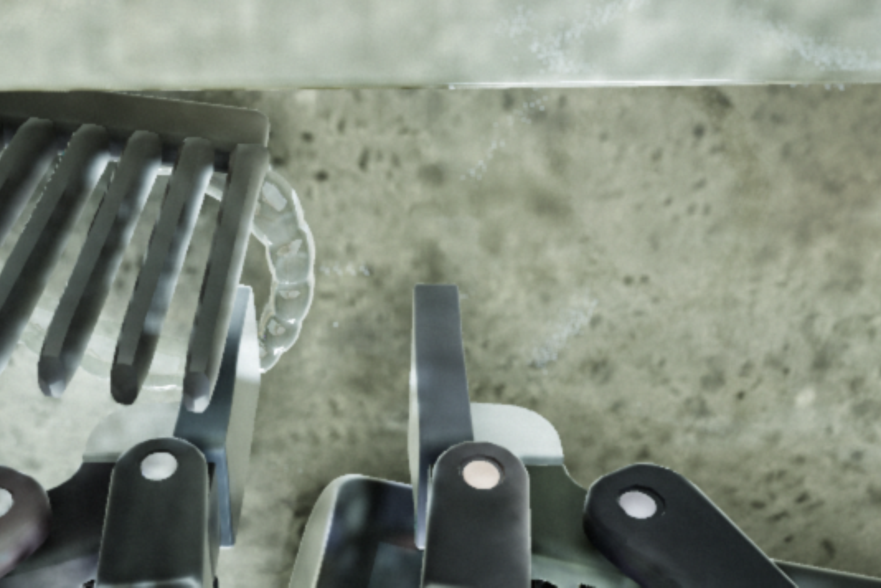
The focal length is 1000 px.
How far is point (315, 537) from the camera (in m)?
0.178
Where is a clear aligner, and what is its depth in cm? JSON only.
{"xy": [289, 227], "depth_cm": 16.3}
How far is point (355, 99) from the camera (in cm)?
16.4
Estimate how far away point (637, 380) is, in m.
0.184
